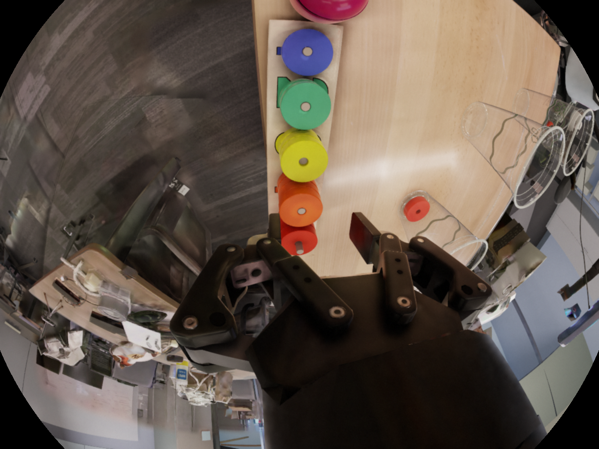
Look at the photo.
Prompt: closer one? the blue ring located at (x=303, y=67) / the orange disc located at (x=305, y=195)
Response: the blue ring

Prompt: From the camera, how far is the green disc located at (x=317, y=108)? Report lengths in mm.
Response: 147 millimetres

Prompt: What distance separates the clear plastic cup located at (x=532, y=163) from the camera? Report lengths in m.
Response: 0.144 metres

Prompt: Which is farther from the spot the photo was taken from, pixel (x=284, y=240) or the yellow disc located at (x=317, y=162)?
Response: pixel (x=284, y=240)

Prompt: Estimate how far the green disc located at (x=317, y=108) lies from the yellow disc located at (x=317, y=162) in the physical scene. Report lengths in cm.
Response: 4.2 centimetres

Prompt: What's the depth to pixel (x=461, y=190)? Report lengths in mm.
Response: 269 millimetres

